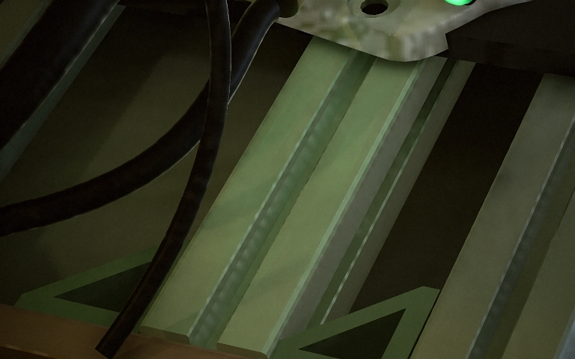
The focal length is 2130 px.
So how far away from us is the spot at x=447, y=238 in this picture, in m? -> Approximately 0.640 metres
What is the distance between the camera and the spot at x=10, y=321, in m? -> Approximately 0.581 metres
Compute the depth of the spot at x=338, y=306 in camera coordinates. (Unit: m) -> Approximately 0.609 metres
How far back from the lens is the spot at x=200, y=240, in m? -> Approximately 0.596 metres
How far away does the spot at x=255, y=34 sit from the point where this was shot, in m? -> Approximately 0.599 metres
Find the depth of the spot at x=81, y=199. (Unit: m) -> Approximately 0.581 metres
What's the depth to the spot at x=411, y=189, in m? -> Approximately 0.656 metres
